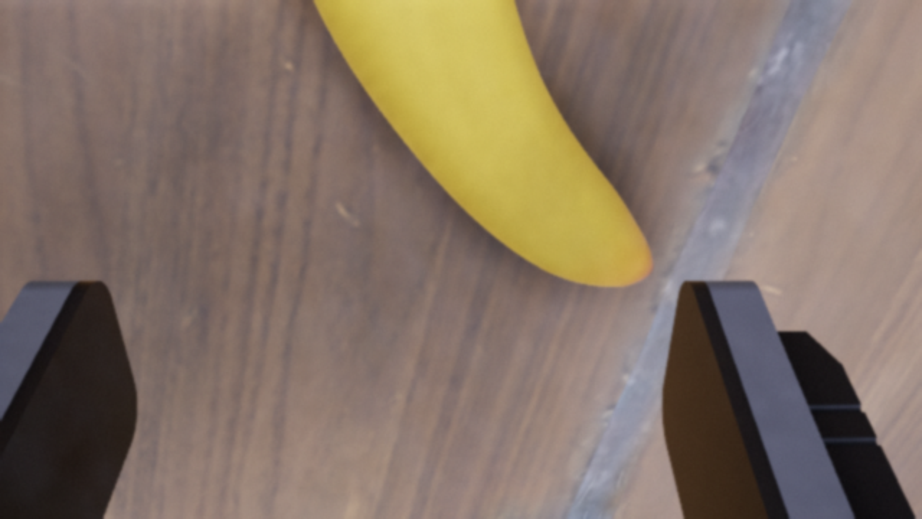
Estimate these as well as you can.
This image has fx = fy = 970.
Input: Robot, how far forward along the gripper's axis is the yellow banana from your fingertips? Reply in plain English.
Output: Around 4 in forward.
Input: Along the direction of approach, how far does point [597, 447] lie ahead of the tips? Reply in plain English.
Output: About 6 in.
Input: sideways move needed to align with point [843, 162]? Reply in plain English.
Output: Looks like 4 in to the right.
Input: Point [198, 172]: nearer than 9 in to the end effector's fingertips?
Output: Yes.
Input: Along the gripper's forward direction, how far do the fingertips have left to point [843, 162]? Reply in plain English.
Output: 6 in along the approach axis.
